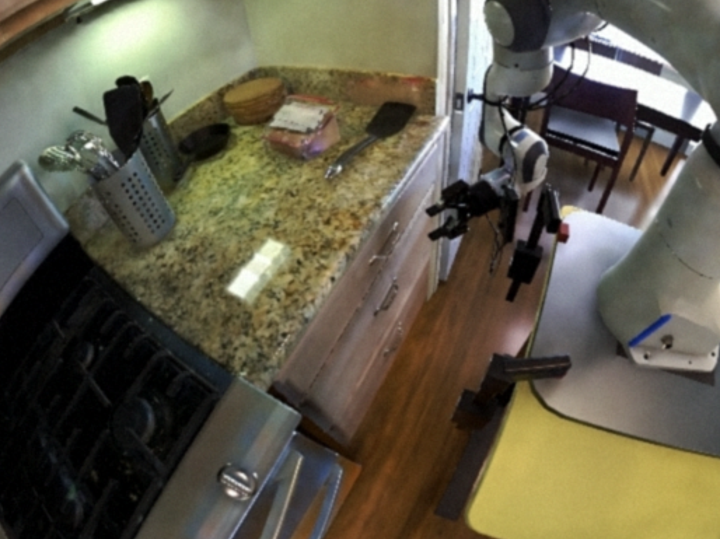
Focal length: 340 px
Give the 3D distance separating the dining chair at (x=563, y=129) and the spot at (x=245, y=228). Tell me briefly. The distance is about 157.2 cm.
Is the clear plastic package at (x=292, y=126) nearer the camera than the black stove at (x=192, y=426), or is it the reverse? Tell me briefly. The black stove is closest.
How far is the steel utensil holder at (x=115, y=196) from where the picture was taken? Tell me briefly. Maybe 49.5 cm.
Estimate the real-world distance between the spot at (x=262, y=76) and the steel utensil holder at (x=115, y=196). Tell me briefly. approx 69.0 cm
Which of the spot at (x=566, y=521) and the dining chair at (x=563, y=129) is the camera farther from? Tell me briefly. The dining chair at (x=563, y=129) is further away.
